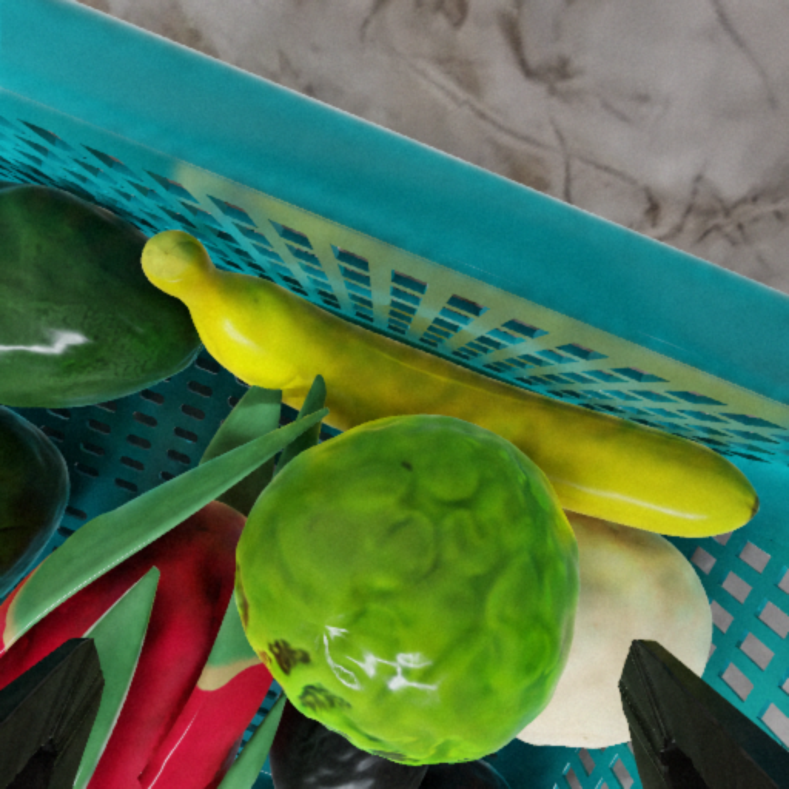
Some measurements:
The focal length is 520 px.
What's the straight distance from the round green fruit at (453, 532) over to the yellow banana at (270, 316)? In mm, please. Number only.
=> 72
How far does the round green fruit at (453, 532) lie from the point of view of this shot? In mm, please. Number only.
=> 91
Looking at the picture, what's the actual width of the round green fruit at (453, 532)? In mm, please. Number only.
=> 66
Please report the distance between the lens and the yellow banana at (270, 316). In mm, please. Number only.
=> 131
